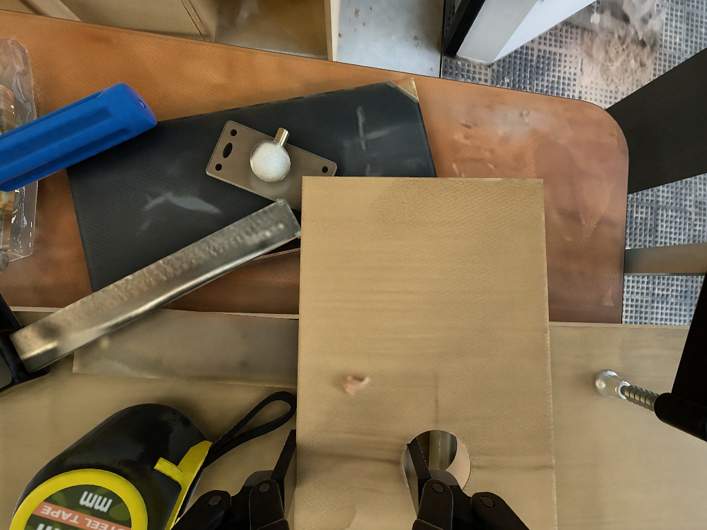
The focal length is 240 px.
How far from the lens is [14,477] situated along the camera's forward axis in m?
0.147

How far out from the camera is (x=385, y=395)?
13.5 cm

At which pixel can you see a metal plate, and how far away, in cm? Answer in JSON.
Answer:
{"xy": [276, 159], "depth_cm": 15.2}

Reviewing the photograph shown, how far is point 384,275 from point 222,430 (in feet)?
0.478

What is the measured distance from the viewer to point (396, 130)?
6.80 inches

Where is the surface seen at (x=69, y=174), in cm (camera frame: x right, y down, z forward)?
(-18.6, -5.9, 15.7)

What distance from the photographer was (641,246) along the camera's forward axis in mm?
1107

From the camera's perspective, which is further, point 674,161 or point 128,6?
point 128,6

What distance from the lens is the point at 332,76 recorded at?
0.625 ft

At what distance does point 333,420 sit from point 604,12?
1.969m

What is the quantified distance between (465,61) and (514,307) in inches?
51.25

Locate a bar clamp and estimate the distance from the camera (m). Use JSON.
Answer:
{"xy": [45, 346], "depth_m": 0.138}

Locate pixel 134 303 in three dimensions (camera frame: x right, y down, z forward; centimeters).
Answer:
(-12.9, 2.3, 14.2)

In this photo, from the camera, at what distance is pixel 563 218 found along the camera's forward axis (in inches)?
7.85

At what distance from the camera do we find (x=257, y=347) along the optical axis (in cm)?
15.3

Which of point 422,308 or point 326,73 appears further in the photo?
point 326,73

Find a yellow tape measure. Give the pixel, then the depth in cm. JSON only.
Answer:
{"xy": [132, 458], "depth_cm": 11.1}

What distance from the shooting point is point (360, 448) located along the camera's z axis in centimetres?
13.3

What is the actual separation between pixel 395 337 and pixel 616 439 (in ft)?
0.624

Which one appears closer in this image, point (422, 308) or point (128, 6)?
point (422, 308)
